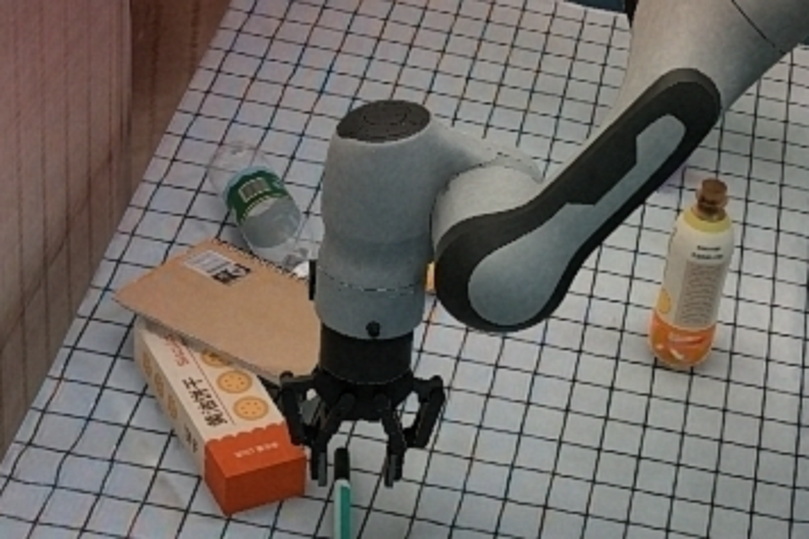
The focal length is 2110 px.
> What's the actual width across the orange juice bottle at (707, 224)?
0.06m.
> what is distance of the orange juice bottle at (707, 224) to the camera
2.01m.
